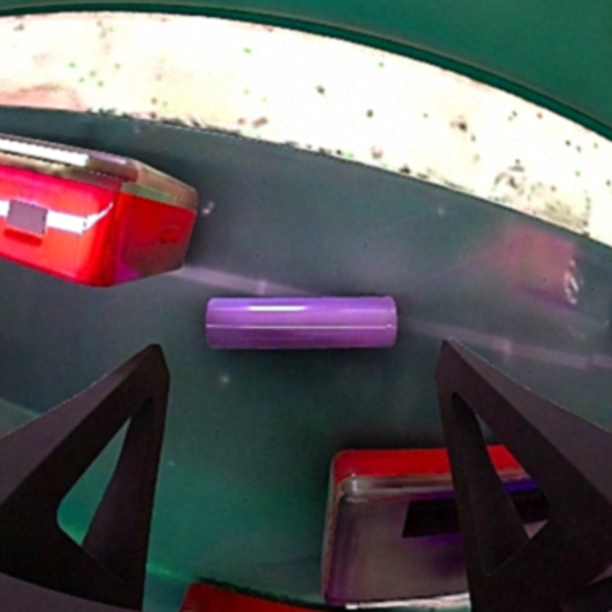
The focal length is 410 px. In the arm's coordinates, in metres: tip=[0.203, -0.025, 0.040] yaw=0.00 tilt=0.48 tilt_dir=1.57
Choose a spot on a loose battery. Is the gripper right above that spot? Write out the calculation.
Loose battery: at (355, 330)
Spot straight below the gripper: (301, 338)
Gap right in the picture ≈ 0.019 m
Gap up in the picture ≈ 0.002 m
Picture right, in the arm's axes = (cos(yaw), sin(yaw)) = (cos(0.00), sin(0.00)) = (1.000, 0.000)
Picture up, in the arm's axes = (-sin(yaw), cos(yaw)) = (0.000, 1.000)
Move = gap right · picture right + gap up · picture up = 0.019 · (1.000, 0.000) + 0.002 · (0.000, 1.000) = (0.019, 0.002) m
Goal = tip + move = (0.203, -0.025) + (0.019, 0.002) = (0.222, -0.023) m
Distance to move = √(0.019² + 0.002²) = 0.019 m
Lined up (within 0.02 m)? 0.019 < 0.02, so yes
